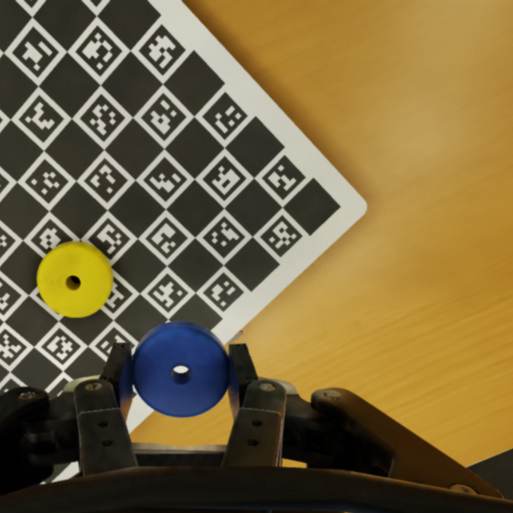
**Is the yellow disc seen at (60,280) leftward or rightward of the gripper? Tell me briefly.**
Left, no doubt.

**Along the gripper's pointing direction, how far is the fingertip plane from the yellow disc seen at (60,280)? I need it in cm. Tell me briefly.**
Estimated 5.4cm.

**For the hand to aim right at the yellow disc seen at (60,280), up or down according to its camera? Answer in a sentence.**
Go up.

